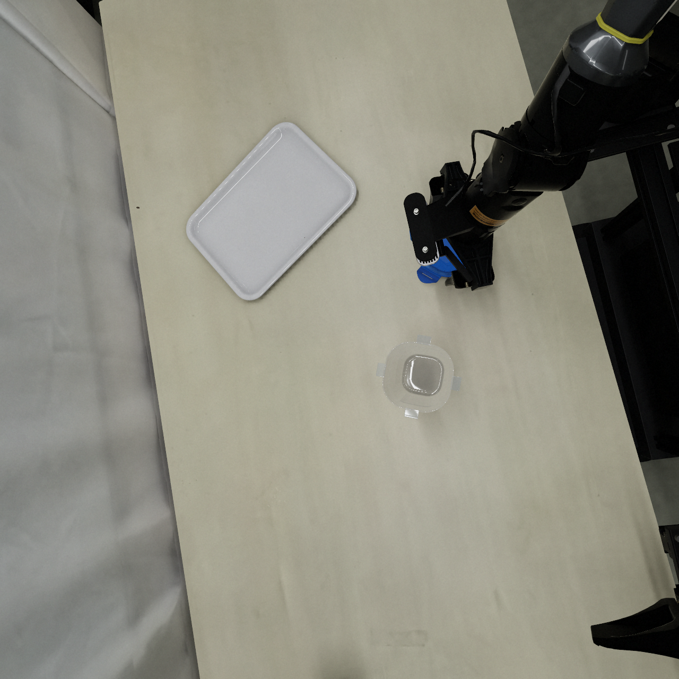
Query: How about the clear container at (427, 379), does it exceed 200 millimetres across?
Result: nope
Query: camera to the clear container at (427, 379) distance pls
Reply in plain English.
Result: The distance between the lens and the clear container at (427, 379) is 597 millimetres.
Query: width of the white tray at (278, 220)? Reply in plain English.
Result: In reality, the white tray at (278, 220) is 258 millimetres wide.
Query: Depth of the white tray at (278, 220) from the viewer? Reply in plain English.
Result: The camera sees the white tray at (278, 220) at a depth of 672 millimetres.
